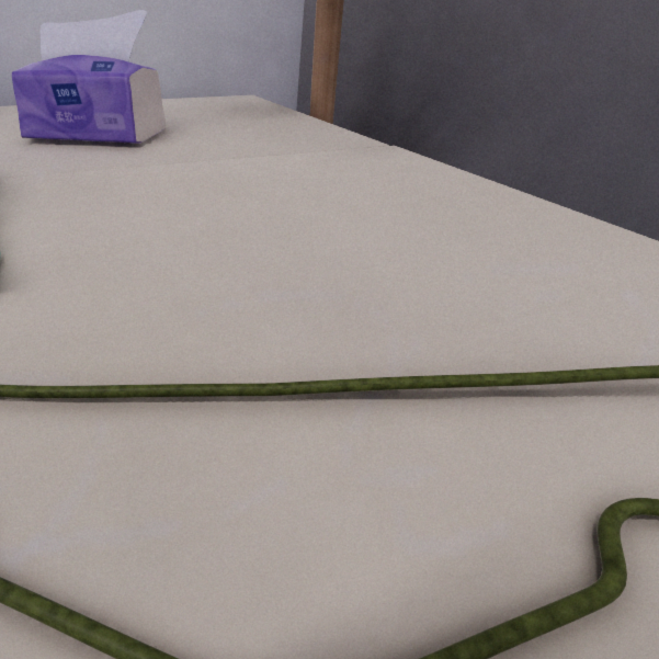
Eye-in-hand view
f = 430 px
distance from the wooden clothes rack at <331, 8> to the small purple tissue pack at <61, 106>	13.8 in
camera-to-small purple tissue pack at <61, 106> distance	15.1 in
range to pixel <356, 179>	14.2 in
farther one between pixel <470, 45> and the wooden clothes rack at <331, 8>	pixel <470, 45>
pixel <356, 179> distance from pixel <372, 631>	12.9 in
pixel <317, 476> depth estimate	4.4 in
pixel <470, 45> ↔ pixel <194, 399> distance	29.9 in
